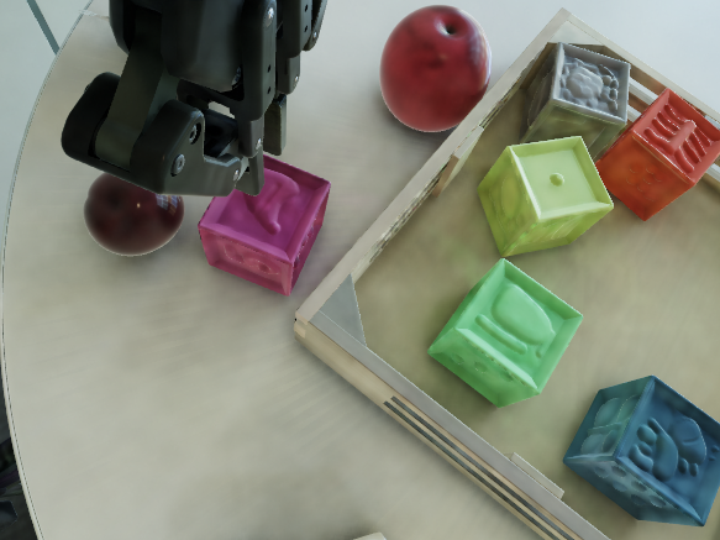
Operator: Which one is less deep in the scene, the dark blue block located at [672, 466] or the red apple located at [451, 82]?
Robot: dark blue block
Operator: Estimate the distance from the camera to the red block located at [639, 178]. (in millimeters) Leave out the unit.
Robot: 369
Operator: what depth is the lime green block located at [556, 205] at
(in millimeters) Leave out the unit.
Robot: 321
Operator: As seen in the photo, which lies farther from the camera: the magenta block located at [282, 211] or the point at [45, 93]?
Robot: point at [45, 93]
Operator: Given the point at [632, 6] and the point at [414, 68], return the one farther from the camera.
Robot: point at [632, 6]
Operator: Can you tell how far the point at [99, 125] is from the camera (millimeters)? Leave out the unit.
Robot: 129
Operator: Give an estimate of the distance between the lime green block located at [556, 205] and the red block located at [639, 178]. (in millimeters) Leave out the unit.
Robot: 94
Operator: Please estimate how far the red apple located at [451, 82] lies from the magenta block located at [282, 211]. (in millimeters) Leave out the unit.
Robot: 138
